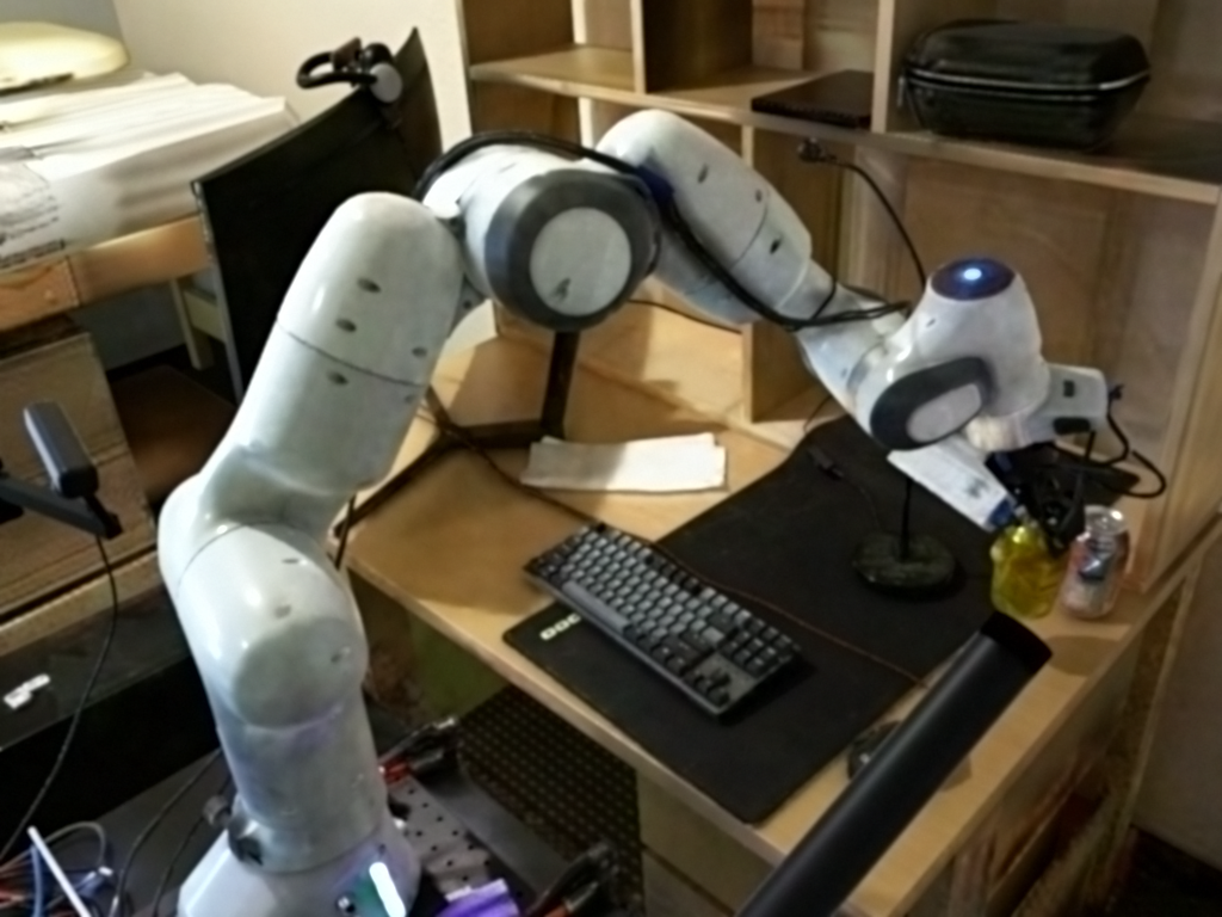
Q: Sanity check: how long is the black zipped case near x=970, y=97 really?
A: 0.26 meters
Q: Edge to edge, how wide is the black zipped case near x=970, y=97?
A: 0.14 meters
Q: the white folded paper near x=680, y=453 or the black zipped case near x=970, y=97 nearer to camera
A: the black zipped case
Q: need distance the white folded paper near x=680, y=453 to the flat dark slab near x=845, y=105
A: 0.54 meters
